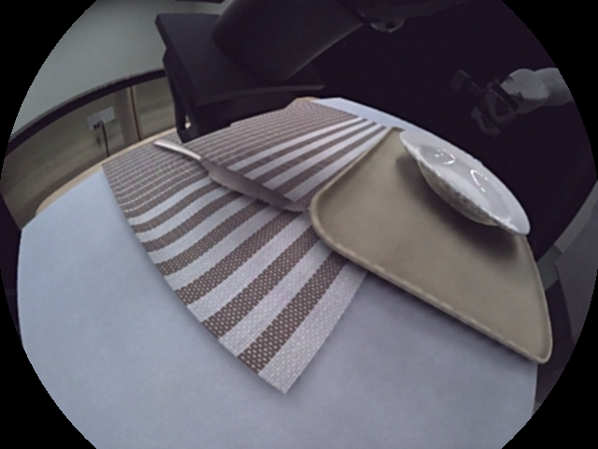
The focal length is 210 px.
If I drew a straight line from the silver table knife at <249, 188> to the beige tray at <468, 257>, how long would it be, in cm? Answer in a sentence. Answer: I'd say 19.3 cm.
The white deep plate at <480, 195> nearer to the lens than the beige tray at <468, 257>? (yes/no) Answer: no
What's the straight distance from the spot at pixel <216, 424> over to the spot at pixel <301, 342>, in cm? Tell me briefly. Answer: Around 5.6 cm, point to point.
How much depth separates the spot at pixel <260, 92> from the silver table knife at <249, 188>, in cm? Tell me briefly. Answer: Something like 6.5 cm.
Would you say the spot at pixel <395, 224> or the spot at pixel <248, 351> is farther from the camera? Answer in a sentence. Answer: The spot at pixel <395, 224> is further away.
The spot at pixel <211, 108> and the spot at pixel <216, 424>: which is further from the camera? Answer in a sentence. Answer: The spot at pixel <211, 108> is further.
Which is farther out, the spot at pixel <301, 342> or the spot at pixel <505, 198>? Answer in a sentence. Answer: It's the spot at pixel <505, 198>.
